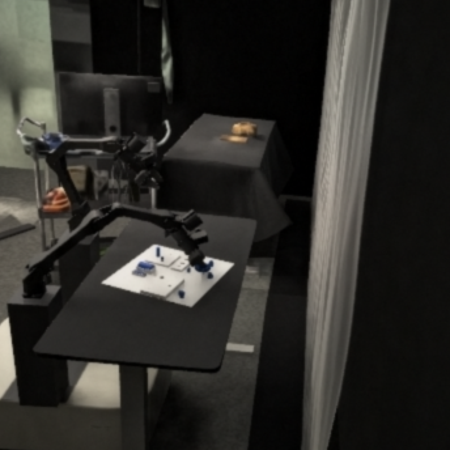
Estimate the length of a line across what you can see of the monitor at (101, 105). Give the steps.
Actual size ≈ 55.5 cm
Endpoints: (60, 103), (162, 108)
Size in the image = √((162 − 60)² + (108 − 103)²) = 102 px
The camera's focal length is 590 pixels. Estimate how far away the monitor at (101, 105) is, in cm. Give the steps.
Distance from the camera = focal length × actual size ÷ size in the image = 590 × 55.5 ÷ 102 = 321.0 cm
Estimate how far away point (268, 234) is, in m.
3.75
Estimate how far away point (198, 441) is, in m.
2.58
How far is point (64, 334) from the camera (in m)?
1.95
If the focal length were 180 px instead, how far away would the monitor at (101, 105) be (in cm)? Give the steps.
Distance from the camera = focal length × actual size ÷ size in the image = 180 × 55.5 ÷ 102 = 97.9 cm
